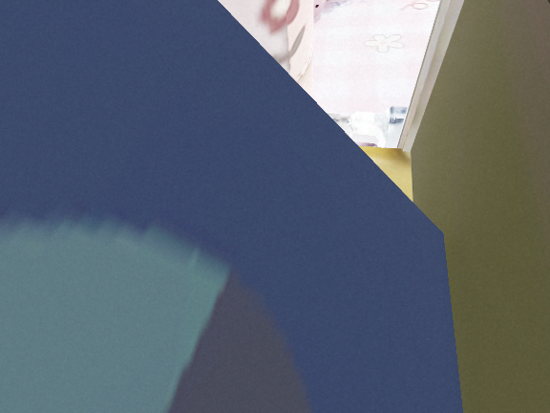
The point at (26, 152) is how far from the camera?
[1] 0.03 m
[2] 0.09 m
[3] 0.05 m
[1] 0.03 m
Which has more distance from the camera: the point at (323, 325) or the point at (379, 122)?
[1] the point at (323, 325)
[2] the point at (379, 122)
[2] the point at (379, 122)
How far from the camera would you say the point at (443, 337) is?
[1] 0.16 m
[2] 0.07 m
[2] 0.07 m
